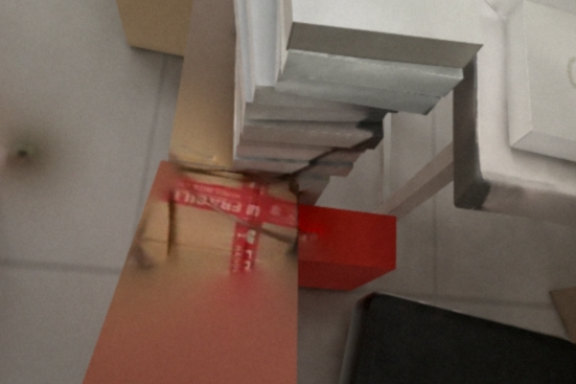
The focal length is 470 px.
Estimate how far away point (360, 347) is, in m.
1.015
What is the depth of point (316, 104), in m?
0.583
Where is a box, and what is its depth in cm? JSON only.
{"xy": [355, 131], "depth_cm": 65.1}
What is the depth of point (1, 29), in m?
1.171
